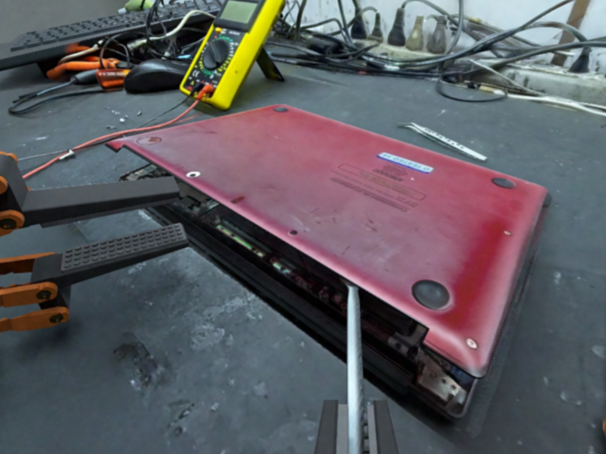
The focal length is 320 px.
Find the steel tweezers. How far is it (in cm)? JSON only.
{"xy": [456, 146], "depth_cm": 36.6}
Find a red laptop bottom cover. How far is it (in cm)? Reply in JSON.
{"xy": [395, 201], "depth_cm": 23.7}
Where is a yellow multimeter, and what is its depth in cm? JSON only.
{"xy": [255, 8], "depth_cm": 44.9}
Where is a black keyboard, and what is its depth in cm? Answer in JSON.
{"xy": [94, 33], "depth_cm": 57.6}
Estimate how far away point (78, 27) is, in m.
0.607
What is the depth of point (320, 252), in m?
0.181
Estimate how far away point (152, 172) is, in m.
0.316
